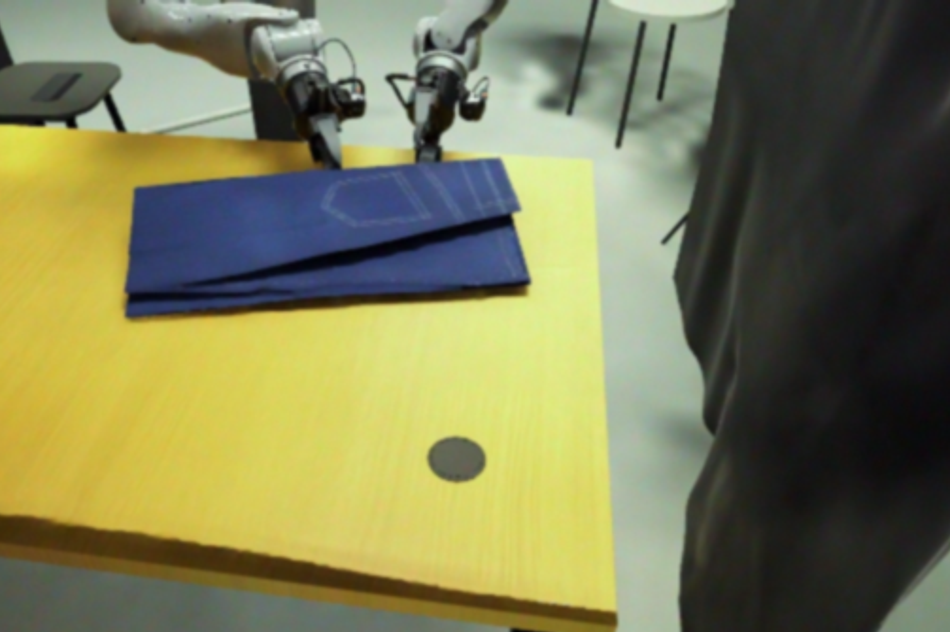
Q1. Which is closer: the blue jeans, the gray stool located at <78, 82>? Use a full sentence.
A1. For the blue jeans versus the gray stool located at <78, 82>, closer to the camera is the blue jeans.

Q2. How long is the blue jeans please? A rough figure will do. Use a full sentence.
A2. The estimated length of the blue jeans is 0.5m.

